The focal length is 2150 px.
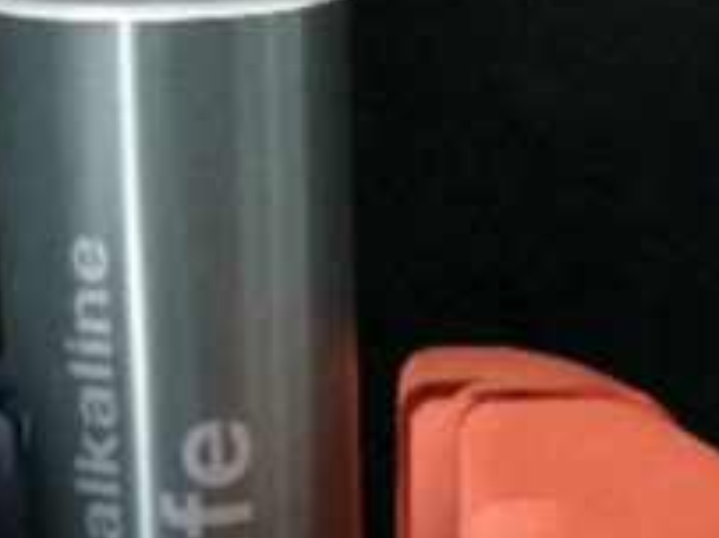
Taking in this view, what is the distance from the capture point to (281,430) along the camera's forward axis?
80 millimetres

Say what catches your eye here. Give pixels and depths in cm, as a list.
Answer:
- grey battery (224, 369): 7.8 cm

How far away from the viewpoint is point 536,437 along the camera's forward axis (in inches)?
3.04

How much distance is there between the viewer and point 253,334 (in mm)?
78

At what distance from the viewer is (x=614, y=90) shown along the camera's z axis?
127mm

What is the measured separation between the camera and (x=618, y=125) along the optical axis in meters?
0.128

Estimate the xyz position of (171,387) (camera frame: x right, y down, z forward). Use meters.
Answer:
(-0.007, 0.004, 0.078)

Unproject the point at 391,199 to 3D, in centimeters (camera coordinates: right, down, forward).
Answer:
(0.2, -0.4, 12.5)

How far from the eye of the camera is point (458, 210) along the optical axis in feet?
0.414

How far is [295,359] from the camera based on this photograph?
80 mm

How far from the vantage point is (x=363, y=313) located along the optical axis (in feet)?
0.408
